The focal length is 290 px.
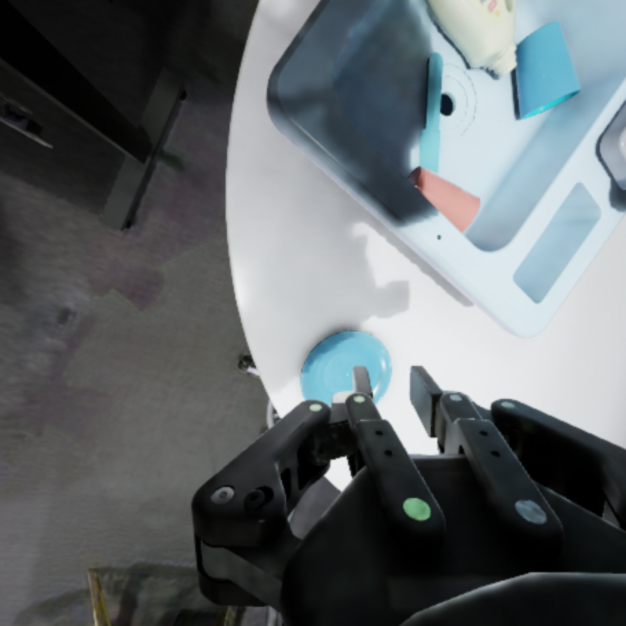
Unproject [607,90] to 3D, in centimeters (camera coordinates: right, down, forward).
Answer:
(22.5, -17.0, 19.4)

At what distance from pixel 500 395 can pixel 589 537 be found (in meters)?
0.351

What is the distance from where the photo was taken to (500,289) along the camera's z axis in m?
0.204

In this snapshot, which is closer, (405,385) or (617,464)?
(617,464)

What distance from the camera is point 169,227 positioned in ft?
3.897

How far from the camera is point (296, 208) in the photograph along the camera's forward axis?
0.851 feet

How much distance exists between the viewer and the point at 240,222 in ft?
0.832

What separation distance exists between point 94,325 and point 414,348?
1332mm

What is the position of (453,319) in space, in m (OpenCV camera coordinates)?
(0.165, 0.006, 0.318)

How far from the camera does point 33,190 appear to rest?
3.557 ft

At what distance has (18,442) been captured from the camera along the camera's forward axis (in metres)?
1.281

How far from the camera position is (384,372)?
30.9cm

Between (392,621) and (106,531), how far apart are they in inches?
75.94

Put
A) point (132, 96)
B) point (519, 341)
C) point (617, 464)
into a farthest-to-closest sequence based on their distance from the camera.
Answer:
point (132, 96), point (519, 341), point (617, 464)

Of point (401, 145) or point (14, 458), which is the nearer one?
point (401, 145)

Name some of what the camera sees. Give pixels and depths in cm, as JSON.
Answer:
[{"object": "toy knife", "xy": [429, 142], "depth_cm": 22.6}, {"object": "blue tumbler", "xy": [541, 79], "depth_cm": 20.5}]

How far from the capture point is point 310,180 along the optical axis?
0.256 m

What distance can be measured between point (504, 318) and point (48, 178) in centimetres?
146.8
